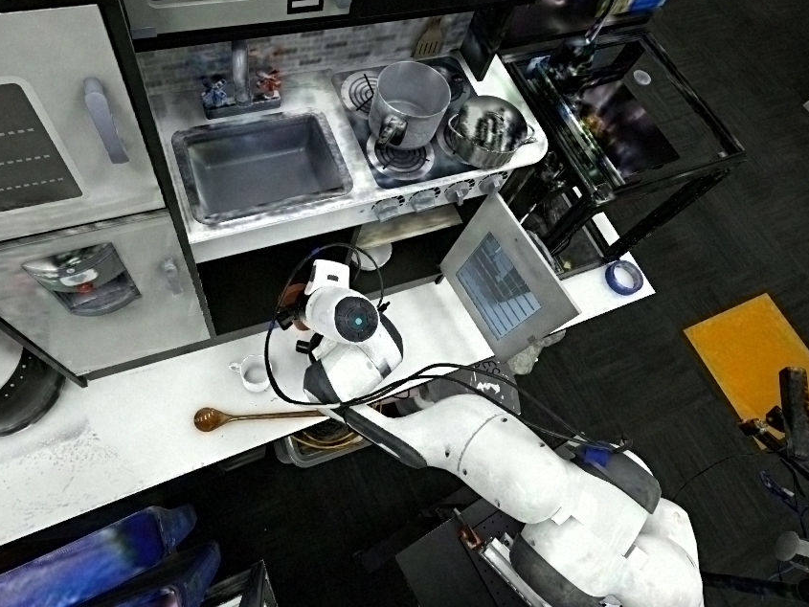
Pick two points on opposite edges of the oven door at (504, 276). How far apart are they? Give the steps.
True size ≈ 28.8 cm
Edge pixels: (470, 222), (543, 337)
Size in pixels = sqrt((543 - 470)^2 + (337 - 222)^2) = 136 px
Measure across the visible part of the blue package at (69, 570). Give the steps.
True size ≈ 9.9 cm
Edge pixels: (59, 547), (84, 602)
Size in pixels = sqrt((84 - 59)^2 + (602 - 547)^2) = 60 px
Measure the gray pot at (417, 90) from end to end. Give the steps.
True size ≈ 14.2 cm
Edge pixels: (399, 150), (419, 63)
Size in pixels = sqrt((419 - 399)^2 + (150 - 63)^2) = 89 px
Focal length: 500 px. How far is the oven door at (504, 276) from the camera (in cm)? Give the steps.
Distance from the camera = focal length * true size / size in pixels = 500 * 28.8 / 136 = 105.9 cm
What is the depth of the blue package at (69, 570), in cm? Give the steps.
Distance from the camera = focal length * true size / size in pixels = 500 * 9.9 / 60 = 82.5 cm
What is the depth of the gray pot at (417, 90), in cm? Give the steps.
Distance from the camera = focal length * true size / size in pixels = 500 * 14.2 / 89 = 79.8 cm
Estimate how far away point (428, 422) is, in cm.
68.4
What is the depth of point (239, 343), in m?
1.217
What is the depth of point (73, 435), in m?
1.081
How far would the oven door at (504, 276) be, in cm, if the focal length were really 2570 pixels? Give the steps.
Distance from the camera = focal length * true size / size in pixels = 2570 * 28.8 / 136 = 544.2 cm
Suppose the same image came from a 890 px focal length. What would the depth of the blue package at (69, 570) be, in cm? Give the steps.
Distance from the camera = focal length * true size / size in pixels = 890 * 9.9 / 60 = 146.8 cm
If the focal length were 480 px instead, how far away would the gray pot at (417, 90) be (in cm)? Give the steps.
Distance from the camera = focal length * true size / size in pixels = 480 * 14.2 / 89 = 76.6 cm
